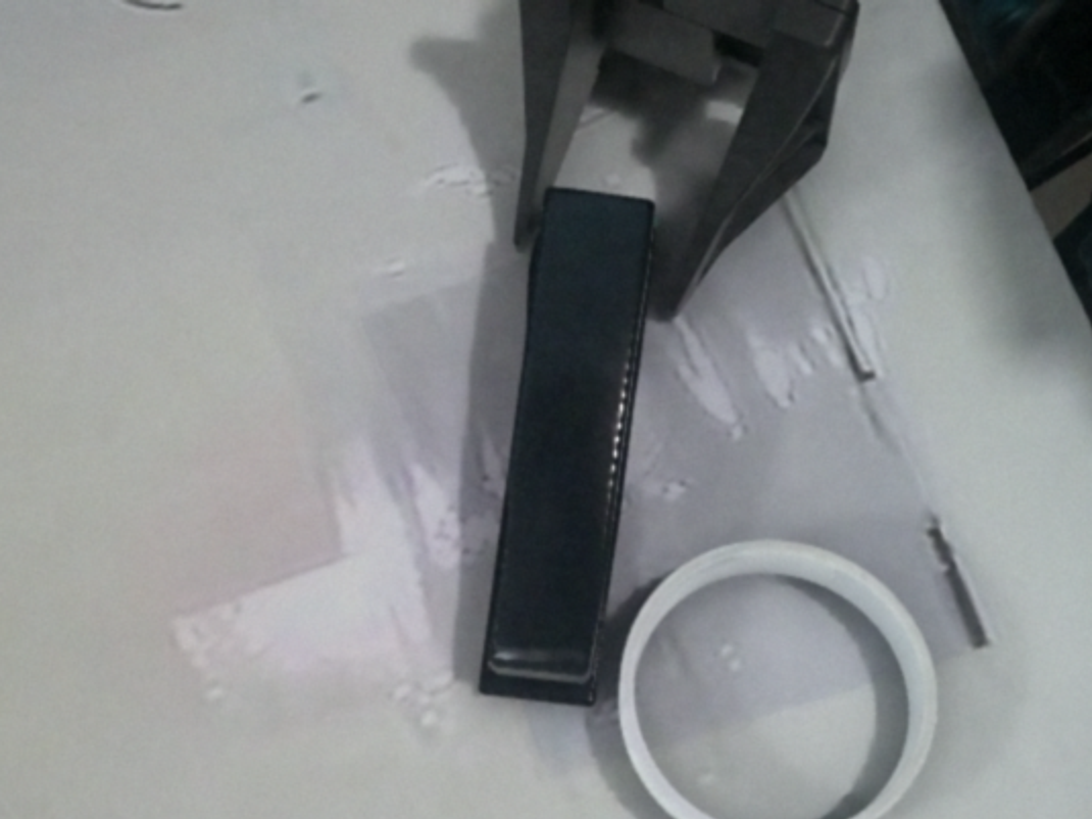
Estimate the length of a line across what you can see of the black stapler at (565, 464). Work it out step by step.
True span: about 16.2 cm
Edge pixels: (536, 702), (600, 192)
Span in the image = sqrt((600 - 536)^2 + (702 - 192)^2) = 514 px
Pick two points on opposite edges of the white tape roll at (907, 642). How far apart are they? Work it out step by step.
True span: about 9.7 cm
Edge pixels: (618, 697), (936, 697)
Span in the image = 936 - 618 = 318 px
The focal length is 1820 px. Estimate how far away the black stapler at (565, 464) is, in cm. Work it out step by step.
Distance from the camera = focal length * true span / span in the image = 1820 * 16.2 / 514 = 57.4 cm
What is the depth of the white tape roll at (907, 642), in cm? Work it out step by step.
Distance from the camera = focal length * true span / span in the image = 1820 * 9.7 / 318 = 55.5 cm
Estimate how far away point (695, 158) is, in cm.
63.3
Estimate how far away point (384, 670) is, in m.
0.593
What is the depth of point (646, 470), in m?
0.606
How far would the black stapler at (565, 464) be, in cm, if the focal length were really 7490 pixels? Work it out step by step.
Distance from the camera = focal length * true span / span in the image = 7490 * 16.2 / 514 = 236.1 cm
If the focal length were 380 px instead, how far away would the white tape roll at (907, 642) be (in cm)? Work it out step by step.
Distance from the camera = focal length * true span / span in the image = 380 * 9.7 / 318 = 11.6 cm
